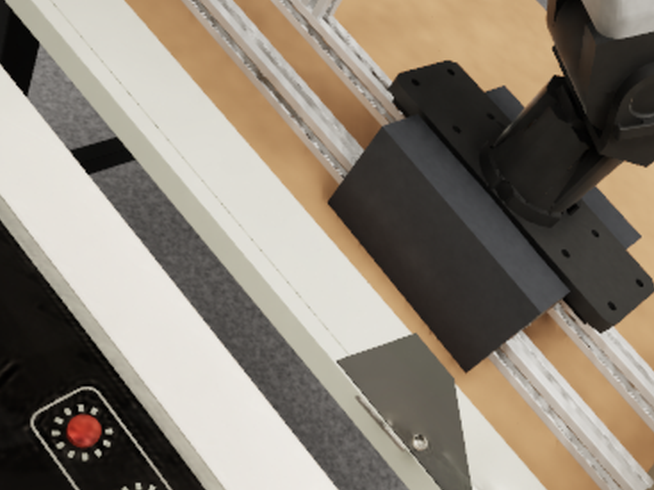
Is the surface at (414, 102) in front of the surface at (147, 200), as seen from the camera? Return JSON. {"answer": true}
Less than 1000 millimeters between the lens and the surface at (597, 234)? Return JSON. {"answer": true}
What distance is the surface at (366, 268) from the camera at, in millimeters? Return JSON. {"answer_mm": 493}
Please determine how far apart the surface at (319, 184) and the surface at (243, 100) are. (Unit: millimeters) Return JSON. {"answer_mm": 78}
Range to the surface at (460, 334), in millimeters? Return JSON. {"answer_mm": 469}
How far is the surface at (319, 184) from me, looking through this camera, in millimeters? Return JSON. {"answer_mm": 520}
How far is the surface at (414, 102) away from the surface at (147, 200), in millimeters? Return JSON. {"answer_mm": 799}
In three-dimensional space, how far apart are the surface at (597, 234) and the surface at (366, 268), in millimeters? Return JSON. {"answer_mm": 145}
